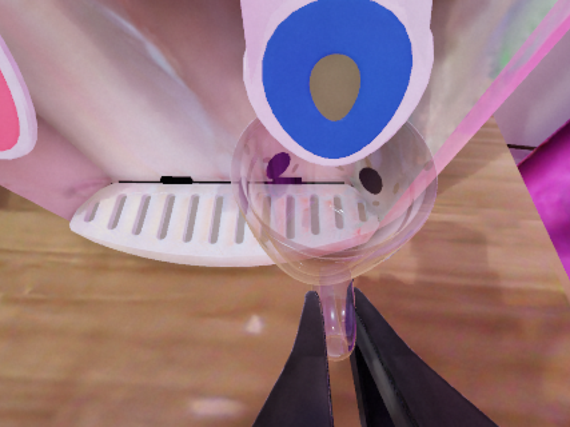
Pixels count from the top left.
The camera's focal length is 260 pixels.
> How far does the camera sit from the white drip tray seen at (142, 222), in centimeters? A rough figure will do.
Somewhere near 19 centimeters.
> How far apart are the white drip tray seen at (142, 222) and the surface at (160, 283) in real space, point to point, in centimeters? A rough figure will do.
About 5 centimeters apart.
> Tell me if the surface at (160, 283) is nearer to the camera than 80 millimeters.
no
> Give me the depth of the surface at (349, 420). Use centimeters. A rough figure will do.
That's 14 centimeters.
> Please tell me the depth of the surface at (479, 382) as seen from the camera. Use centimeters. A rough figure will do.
Roughly 15 centimeters.
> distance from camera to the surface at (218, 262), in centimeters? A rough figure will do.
Roughly 18 centimeters from the viewpoint.
